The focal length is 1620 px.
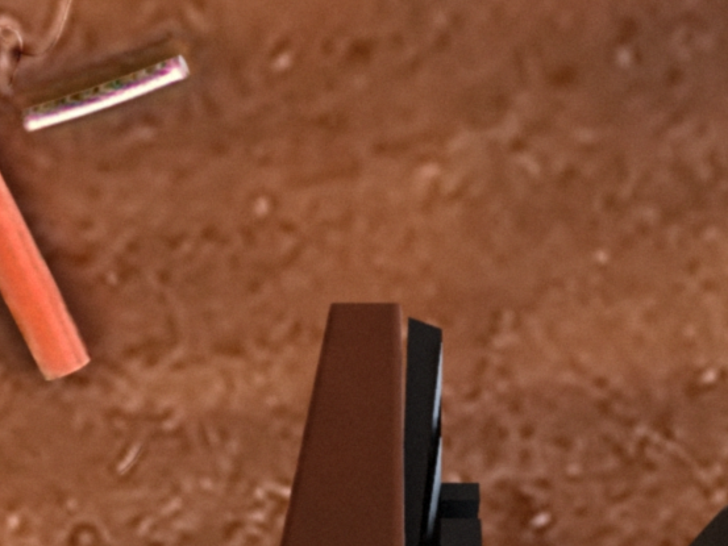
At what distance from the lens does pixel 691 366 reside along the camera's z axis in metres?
0.24

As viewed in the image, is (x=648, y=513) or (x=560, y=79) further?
(x=648, y=513)

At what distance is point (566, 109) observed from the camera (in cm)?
23.1

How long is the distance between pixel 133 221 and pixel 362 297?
0.04 meters

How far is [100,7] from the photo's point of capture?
0.766 feet

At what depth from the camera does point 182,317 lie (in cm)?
24.8

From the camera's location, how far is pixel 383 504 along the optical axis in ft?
0.26

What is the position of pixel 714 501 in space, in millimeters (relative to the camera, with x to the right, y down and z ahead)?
(54, 35, 249)

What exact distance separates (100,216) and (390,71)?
0.05 meters

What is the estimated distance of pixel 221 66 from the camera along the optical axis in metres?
0.23

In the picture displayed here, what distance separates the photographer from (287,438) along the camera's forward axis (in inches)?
9.96

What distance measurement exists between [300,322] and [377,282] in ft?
0.04

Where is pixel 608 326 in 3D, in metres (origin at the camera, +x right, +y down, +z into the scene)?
(0.037, 0.008, 0.242)

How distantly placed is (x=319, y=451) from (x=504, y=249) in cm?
15.8

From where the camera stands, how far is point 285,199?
24.0 cm
